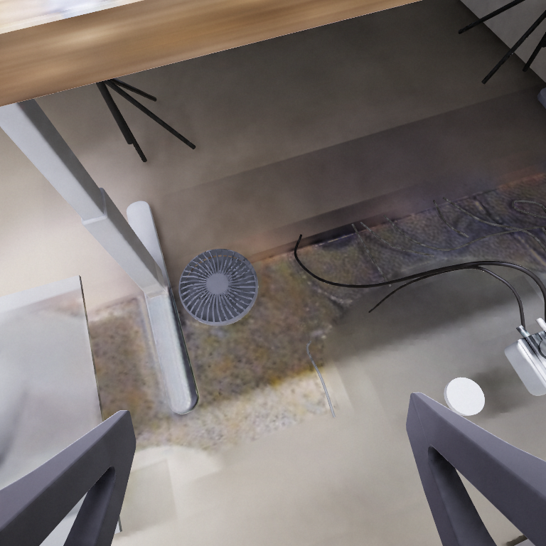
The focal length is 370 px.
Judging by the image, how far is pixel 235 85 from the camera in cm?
143.5

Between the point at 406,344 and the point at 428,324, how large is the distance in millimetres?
83

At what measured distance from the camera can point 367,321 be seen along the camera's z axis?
3.172 feet

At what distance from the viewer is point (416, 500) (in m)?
0.78

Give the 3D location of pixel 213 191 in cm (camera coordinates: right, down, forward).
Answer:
(-19.5, -26.7, 119.9)

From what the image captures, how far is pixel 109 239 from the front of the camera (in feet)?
2.44

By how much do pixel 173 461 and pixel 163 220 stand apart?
27.17 inches

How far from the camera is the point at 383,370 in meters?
0.91

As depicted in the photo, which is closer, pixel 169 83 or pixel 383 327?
pixel 383 327

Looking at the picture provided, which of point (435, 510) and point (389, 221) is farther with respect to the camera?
point (389, 221)

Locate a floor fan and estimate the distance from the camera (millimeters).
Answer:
(228,284), 945 millimeters

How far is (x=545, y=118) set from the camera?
4.134 ft

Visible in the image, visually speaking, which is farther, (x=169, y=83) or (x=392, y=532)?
(x=169, y=83)

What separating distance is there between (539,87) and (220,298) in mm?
1384

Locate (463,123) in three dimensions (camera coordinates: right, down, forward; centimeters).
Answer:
(66.1, -52.0, 127.2)

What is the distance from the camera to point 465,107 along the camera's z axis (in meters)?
1.31

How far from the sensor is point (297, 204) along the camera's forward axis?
1.16 metres

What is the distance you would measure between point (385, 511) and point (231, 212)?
874 mm
